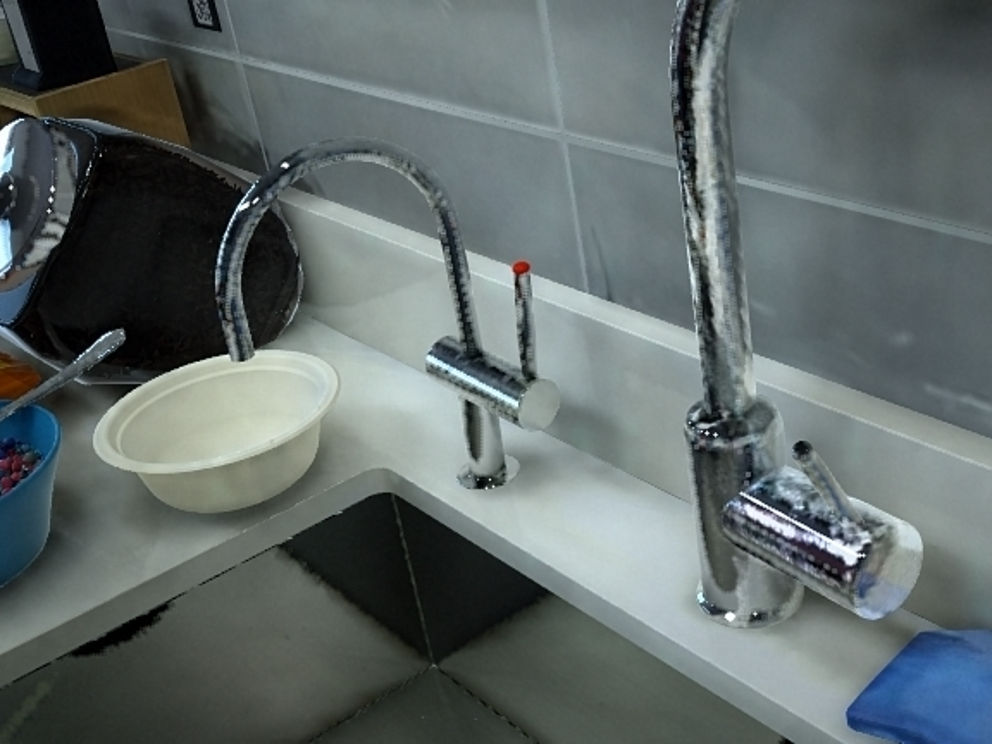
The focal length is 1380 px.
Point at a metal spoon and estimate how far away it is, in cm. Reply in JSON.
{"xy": [90, 359], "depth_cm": 90.8}
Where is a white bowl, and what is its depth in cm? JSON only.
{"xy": [259, 415], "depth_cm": 93.8}
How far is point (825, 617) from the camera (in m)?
0.690
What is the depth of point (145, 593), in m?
0.808
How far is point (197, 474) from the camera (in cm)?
82.4
